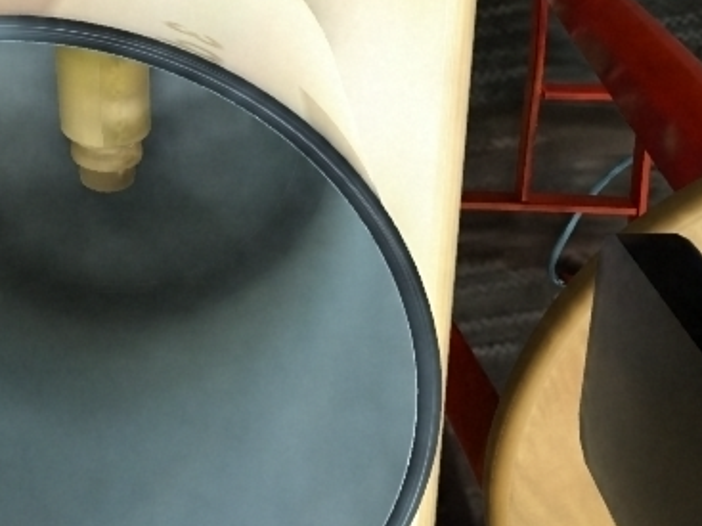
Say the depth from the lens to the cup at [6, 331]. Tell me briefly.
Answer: 19.2 cm, roughly.
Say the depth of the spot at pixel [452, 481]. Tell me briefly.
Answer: 139.8 cm, roughly.
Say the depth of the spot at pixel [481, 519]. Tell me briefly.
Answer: 142.1 cm, roughly.
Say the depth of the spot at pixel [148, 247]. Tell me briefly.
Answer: 20.6 cm, roughly.
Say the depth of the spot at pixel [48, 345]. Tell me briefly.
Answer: 19.4 cm, roughly.
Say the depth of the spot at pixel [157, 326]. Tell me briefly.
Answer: 20.4 cm, roughly.
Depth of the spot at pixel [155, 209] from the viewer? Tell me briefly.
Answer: 20.3 cm from the camera.
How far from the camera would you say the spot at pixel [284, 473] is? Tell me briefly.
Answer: 14.9 cm, roughly.
